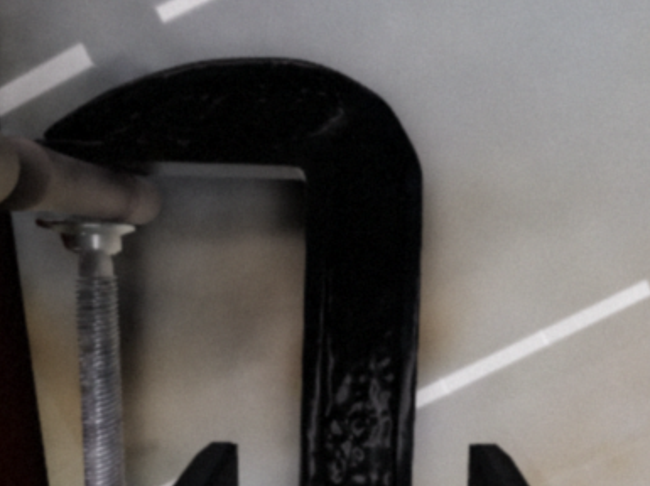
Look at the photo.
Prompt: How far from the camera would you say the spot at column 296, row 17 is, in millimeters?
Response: 118 mm

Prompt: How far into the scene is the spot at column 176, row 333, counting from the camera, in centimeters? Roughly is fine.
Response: 13 cm

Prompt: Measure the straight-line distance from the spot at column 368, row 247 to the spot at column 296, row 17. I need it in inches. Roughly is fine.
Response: 4 in

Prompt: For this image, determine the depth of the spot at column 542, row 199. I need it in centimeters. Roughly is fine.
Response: 10 cm

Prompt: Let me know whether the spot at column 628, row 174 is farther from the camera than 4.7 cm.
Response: yes

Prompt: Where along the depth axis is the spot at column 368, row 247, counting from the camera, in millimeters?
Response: 100 mm

